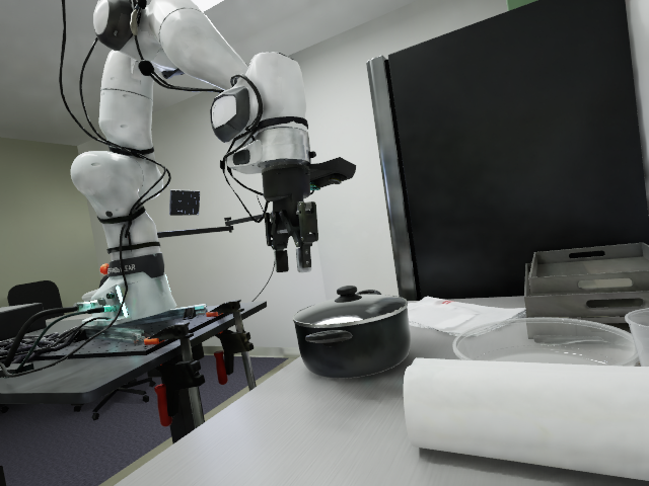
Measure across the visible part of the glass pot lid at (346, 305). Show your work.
Actual size ≈ 24.3 cm
Edge pixels: (298, 311), (405, 299)
Size in the image = √((405 - 298)² + (311 - 299)²) = 108 px
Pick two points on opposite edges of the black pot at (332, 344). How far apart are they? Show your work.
Actual size ≈ 22.3 cm
Edge pixels: (300, 354), (410, 338)
Size in the image = √((410 - 300)² + (354 - 338)²) = 111 px
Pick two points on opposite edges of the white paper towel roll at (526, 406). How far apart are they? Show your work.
Actual size ≈ 10.4 cm
Edge pixels: (525, 462), (528, 362)
Size in the image = √((528 - 525)² + (462 - 362)²) = 100 px
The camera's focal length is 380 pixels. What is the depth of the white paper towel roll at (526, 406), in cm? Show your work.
Distance = focal length × actual size / size in the image = 380 × 10.4 / 100 = 39.5 cm
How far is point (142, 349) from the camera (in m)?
0.747
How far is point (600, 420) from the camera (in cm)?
36.0
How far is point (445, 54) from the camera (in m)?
1.224
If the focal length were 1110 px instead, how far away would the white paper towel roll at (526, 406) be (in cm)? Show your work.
Distance = focal length × actual size / size in the image = 1110 × 10.4 / 100 = 115.4 cm
